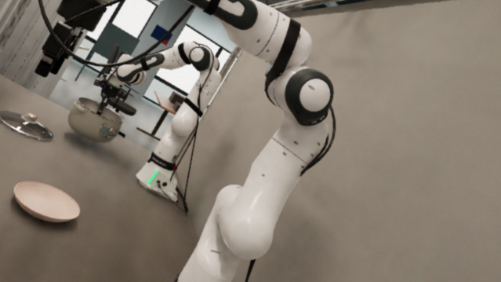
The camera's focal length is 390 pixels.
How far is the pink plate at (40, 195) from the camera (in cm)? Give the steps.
Real size ≈ 19.7 cm
Edges: (14, 190), (78, 215)
Size in the image = sqrt((78 - 14)^2 + (215 - 190)^2) = 69 px
Distance = focal length * real size / size in the image = 390 * 19.7 / 69 = 111.3 cm
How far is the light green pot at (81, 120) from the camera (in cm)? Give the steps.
Real size ≈ 24.8 cm
Edges: (70, 110), (118, 132)
Size in the image = sqrt((118 - 70)^2 + (132 - 110)^2) = 53 px
Distance = focal length * real size / size in the image = 390 * 24.8 / 53 = 182.5 cm
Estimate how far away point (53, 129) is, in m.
1.90
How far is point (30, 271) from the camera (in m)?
0.90
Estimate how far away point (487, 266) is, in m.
0.63
